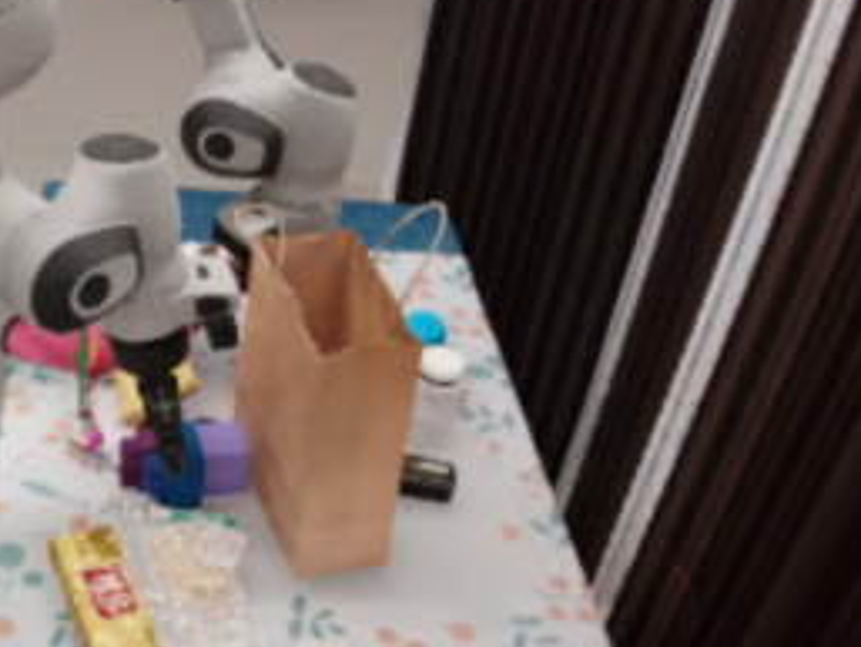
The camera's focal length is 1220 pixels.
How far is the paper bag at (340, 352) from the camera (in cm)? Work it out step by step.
Physical size ~ 34.1 cm
Endpoints: (340, 232), (340, 573)
Apparent size = 573 - 232 = 341 px
Distance from the camera = focal length * physical size / apparent size = 1220 * 34.1 / 341 = 122.0 cm
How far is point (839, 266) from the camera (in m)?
1.16
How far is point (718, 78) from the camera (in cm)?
161.2
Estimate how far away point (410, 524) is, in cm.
126.6
